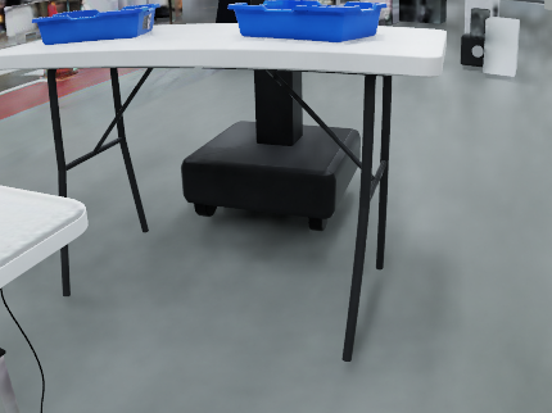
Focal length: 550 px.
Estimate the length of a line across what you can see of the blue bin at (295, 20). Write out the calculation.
Actual size ~ 33.1 cm
Endpoints: (236, 18), (378, 23)
Apparent size = sqrt((378 - 236)**2 + (23 - 18)**2) = 142 px
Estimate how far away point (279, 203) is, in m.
1.895
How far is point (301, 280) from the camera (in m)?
1.705
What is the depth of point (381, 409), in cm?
115.7
